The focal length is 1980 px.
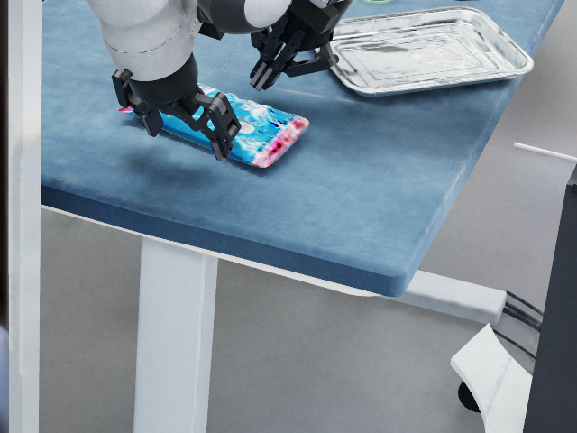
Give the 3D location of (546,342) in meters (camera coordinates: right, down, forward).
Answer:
(0.307, 0.149, 2.347)

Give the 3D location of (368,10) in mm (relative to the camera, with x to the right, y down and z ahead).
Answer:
(104, -267, 2565)

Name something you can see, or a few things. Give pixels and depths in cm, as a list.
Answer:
- silver metal tray [416,64]: 244.4 cm

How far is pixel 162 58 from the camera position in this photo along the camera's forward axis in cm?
202.2

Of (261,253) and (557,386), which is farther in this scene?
(557,386)

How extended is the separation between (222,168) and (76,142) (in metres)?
0.169

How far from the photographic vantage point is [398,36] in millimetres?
2504

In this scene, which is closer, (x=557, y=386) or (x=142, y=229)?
(x=142, y=229)

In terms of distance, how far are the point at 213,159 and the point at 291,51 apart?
159 mm

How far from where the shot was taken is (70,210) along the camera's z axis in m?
2.160

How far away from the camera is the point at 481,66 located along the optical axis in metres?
2.452

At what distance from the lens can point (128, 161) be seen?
2200mm

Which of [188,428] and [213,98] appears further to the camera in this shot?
[188,428]

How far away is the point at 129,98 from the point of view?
218.1 cm

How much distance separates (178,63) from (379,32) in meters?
0.527

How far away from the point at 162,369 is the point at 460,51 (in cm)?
54.7

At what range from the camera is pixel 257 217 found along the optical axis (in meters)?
2.120

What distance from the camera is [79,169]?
2177 millimetres
